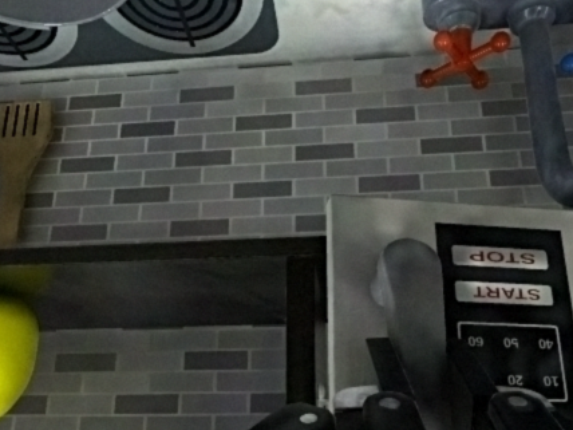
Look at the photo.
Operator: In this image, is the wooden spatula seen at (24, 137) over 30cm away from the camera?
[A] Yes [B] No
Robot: A
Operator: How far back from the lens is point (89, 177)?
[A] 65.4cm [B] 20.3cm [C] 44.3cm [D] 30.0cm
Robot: C
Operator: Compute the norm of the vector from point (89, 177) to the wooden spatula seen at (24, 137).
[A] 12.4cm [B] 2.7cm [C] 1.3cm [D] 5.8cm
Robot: D
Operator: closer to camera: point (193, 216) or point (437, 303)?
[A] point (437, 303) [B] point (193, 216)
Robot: A
